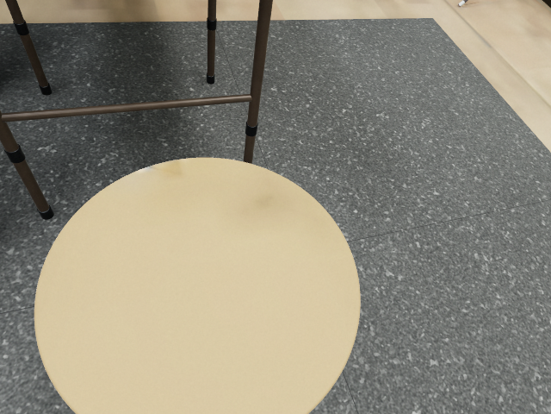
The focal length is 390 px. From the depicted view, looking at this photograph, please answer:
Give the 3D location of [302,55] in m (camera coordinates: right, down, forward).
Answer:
(0.099, -0.553, 1.442)

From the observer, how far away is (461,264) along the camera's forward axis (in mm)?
1015

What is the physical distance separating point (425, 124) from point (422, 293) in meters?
0.632

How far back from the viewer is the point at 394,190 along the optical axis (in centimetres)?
112.9

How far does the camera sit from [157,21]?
142.4cm

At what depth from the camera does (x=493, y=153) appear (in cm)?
128.8

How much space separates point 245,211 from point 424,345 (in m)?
0.625

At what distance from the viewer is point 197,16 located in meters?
1.503

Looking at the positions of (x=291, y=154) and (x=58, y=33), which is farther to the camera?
(x=58, y=33)

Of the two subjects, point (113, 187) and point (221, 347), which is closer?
point (221, 347)

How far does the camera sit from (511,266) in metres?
1.034

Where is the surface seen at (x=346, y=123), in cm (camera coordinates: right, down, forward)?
(22.8, -26.7, 126.3)

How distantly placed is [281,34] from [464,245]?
1.008 meters

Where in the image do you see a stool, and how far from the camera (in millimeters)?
(176, 274), 412 millimeters

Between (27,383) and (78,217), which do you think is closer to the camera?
(78,217)

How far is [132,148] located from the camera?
1.072 m

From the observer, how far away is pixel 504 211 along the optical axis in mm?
1145

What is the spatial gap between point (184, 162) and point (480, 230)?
91.5 centimetres
